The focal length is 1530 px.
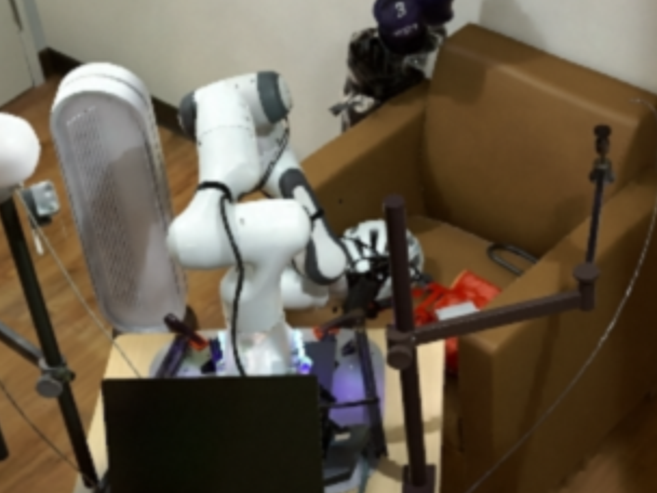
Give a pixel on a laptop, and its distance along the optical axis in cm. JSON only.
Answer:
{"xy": [215, 483], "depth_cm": 257.0}

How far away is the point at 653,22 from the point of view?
3.31 meters

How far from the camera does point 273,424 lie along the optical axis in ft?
8.32

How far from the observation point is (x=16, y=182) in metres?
2.31

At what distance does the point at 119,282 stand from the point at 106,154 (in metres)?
0.37

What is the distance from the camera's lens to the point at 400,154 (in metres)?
3.72

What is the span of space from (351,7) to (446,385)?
1165mm

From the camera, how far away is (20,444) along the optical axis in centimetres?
396.4

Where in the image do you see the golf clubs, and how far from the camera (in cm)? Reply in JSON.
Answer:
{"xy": [411, 7], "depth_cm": 345.2}

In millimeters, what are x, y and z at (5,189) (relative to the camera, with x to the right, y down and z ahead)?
(-482, -85, 2324)

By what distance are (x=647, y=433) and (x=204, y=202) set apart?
152.8 cm

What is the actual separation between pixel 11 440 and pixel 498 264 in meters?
1.34

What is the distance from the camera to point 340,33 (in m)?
4.10

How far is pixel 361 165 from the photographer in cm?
361.7

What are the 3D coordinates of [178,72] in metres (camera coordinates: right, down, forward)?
(-0.460, -0.535, 4.758)

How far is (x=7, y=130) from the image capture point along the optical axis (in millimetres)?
2248
